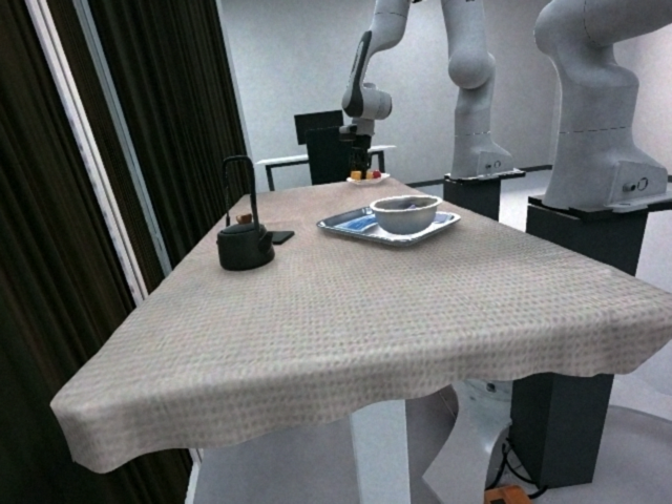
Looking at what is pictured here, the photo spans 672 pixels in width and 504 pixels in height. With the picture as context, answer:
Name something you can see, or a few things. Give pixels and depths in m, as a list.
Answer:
- steel bowl (389, 218): 0.583 m
- black teapot (258, 243): 0.526 m

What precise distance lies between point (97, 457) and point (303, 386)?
0.19 m

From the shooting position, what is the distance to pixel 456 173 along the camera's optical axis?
1.10 m

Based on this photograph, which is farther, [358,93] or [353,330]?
[358,93]

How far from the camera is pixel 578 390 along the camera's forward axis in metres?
0.73

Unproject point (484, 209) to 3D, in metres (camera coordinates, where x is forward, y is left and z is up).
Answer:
(1.100, -0.503, 0.144)

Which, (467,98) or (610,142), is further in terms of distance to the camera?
(467,98)

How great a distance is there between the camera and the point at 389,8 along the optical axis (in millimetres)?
1005

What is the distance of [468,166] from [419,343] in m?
0.92

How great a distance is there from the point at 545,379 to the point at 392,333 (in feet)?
2.08

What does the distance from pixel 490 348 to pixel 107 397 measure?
351 mm

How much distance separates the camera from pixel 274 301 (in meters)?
0.41

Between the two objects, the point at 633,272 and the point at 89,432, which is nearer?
the point at 89,432

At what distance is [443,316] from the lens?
0.34 meters

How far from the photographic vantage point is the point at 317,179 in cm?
236.1

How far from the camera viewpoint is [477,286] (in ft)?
1.29

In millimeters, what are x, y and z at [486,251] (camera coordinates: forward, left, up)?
(493, -229, 1)

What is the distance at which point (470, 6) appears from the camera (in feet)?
3.06
